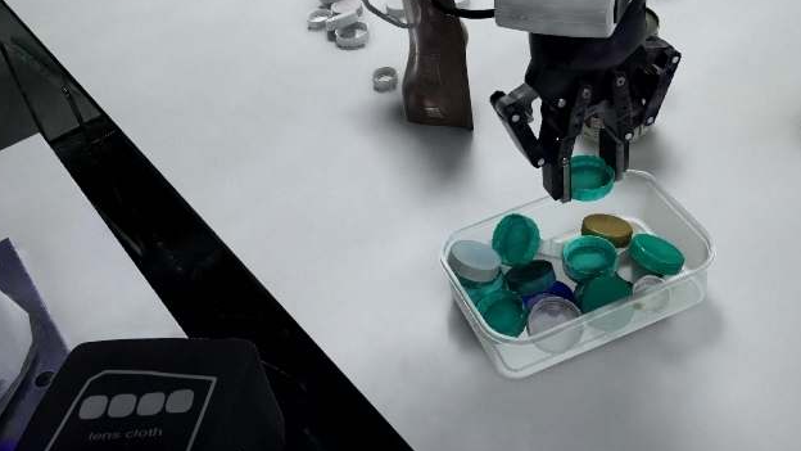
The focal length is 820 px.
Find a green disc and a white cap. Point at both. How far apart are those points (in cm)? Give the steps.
Green disc: at (583, 167), depth ≈ 62.1 cm
White cap: at (484, 267), depth ≈ 60.1 cm
Difference in the image plane ≈ 10.6 cm
Depth difference = 62.1 - 60.1 = 2.0 cm
Total distance = sqrt(difference in the image plane^2 + depth difference^2) = sqrt(10.6^2 + 2.0^2) = 10.8 cm
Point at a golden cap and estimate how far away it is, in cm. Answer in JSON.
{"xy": [600, 228], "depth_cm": 64.7}
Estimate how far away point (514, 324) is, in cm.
60.1
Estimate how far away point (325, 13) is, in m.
1.022
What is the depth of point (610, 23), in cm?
42.2
